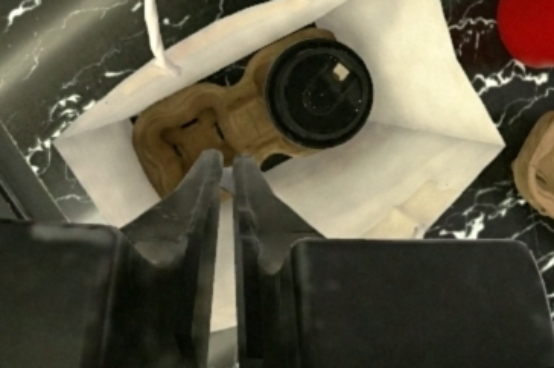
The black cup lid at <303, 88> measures nine centimetres across.
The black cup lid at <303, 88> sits thirty-nine centimetres from the camera.
